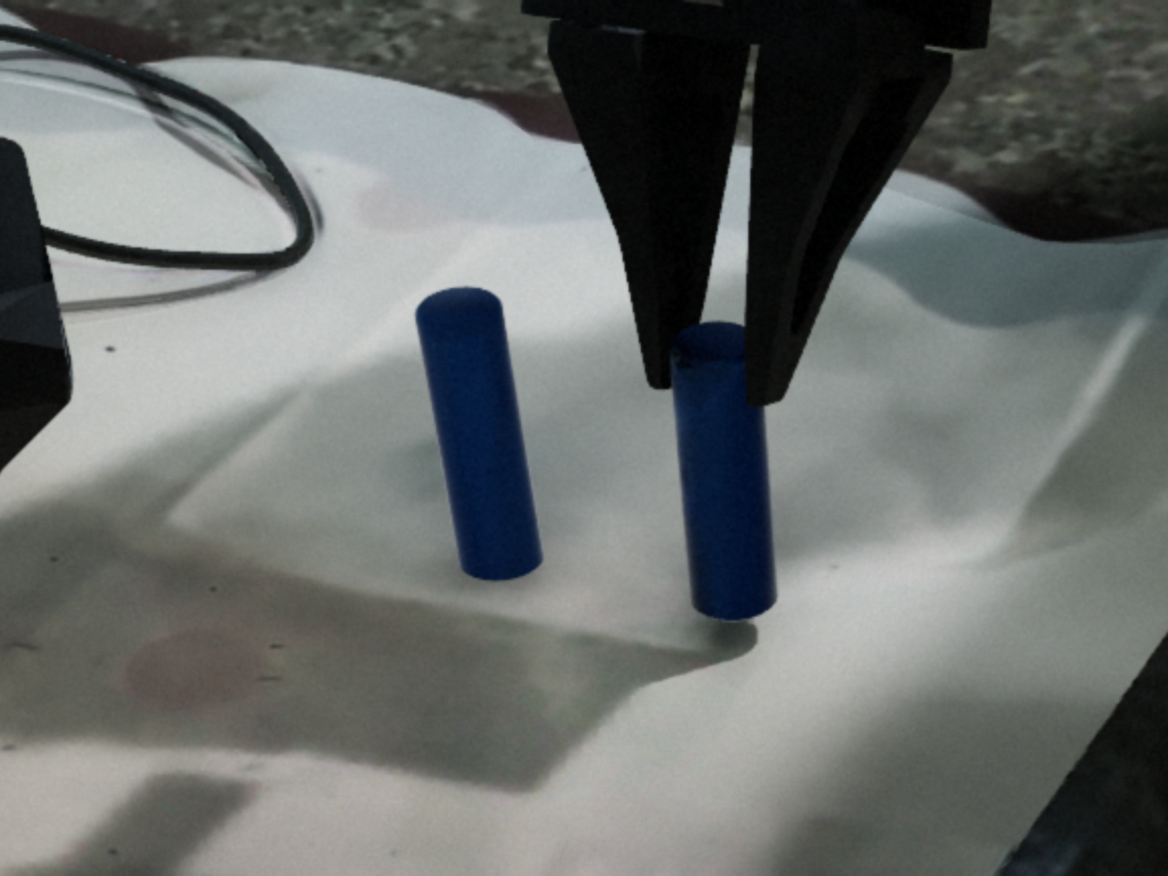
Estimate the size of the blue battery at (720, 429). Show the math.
Real size ≈ 6.4 cm
Edge pixels: (712, 320), (736, 620)
Size in the image = √((736 - 712)² + (620 - 320)²) = 301 px
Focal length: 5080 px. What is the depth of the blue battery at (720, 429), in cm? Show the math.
Distance = focal length · real size / size in the image = 5080 · 6.4 / 301 = 108.0 cm
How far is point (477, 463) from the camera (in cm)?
106.6
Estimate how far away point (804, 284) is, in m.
1.025
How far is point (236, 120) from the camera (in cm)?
124.9
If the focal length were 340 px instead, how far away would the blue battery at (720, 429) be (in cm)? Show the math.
Distance = focal length · real size / size in the image = 340 · 6.4 / 301 = 7.2 cm
